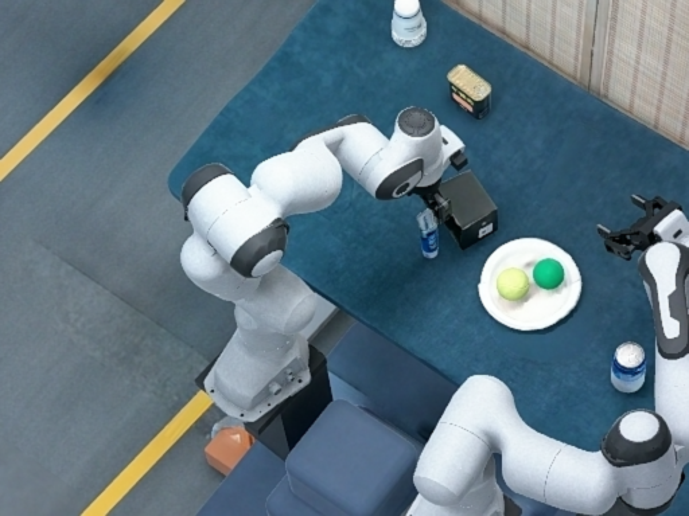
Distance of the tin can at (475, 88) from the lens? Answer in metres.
about 4.67 metres
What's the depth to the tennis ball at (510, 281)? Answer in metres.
about 4.48 metres
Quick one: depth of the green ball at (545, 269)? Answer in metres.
about 4.49 metres
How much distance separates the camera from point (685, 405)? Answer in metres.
about 3.93 metres
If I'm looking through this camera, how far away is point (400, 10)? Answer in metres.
about 4.74 metres
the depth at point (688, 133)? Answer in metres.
about 4.65 metres
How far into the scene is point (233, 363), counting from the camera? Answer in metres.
about 4.40 metres
